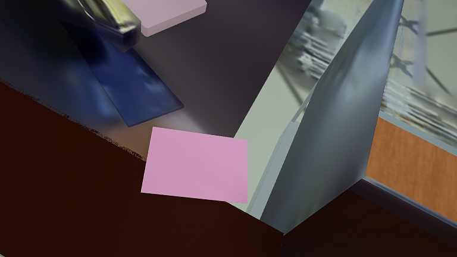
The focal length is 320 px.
Operator: how long the pink slip located at column 210, row 171 is (centimetres)?
Robot: ~14.0 centimeters.
Operator: Calculate the distance from the dark blue rectangle located at column 127, row 71 to the pink slip located at column 210, row 171. (in centimetres)
Robot: ~20.5 centimeters.
